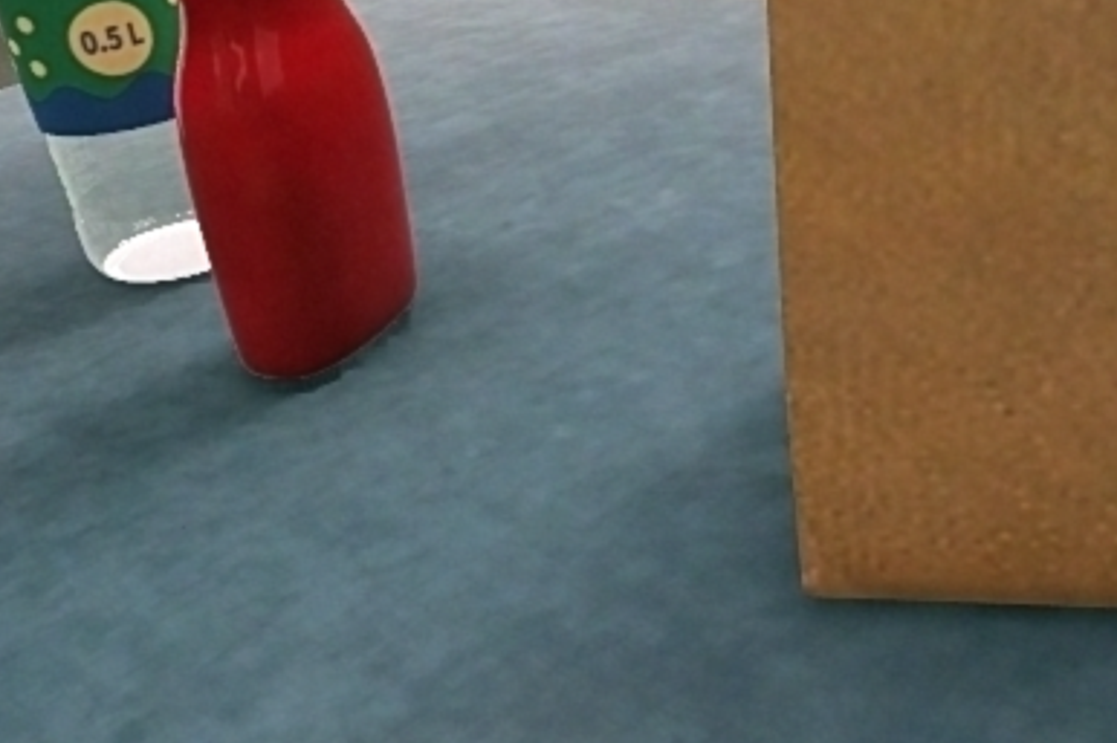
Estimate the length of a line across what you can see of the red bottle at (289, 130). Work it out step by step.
Actual size ≈ 6.4 cm
Endpoints: (182, 152), (390, 111)
Size in pixels = √((390 - 182)² + (152 - 111)²) = 212 px
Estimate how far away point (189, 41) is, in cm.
36.8
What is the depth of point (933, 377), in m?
0.254
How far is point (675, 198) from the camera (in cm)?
50.8
